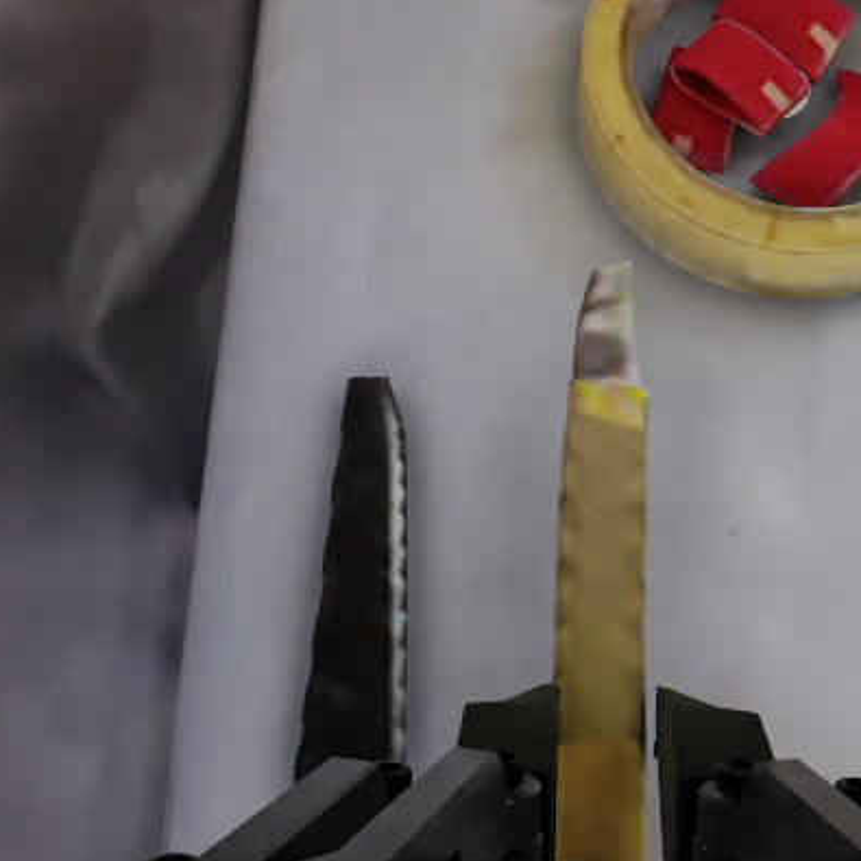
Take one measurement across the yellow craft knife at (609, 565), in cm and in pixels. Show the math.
Real span ≈ 1.5 cm
Endpoints: (555, 565), (646, 565)
Apparent span = 646 - 555 = 91 px
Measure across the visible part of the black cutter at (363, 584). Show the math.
Real span ≈ 1.7 cm
Endpoints: (320, 579), (409, 590)
Apparent span = √((409 - 320)² + (590 - 579)²) = 90 px
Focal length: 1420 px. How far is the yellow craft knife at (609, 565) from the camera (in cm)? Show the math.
Depth = focal length · real span / apparent span = 1420 · 1.5 / 91 = 23.4 cm
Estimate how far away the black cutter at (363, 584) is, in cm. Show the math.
Depth = focal length · real span / apparent span = 1420 · 1.7 / 90 = 26.8 cm
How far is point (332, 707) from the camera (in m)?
0.257
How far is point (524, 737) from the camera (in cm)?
18.2
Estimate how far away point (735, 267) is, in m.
0.288
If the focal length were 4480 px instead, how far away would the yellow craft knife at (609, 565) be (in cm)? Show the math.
Depth = focal length · real span / apparent span = 4480 · 1.5 / 91 = 73.8 cm
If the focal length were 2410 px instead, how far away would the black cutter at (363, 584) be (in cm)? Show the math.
Depth = focal length · real span / apparent span = 2410 · 1.7 / 90 = 45.5 cm
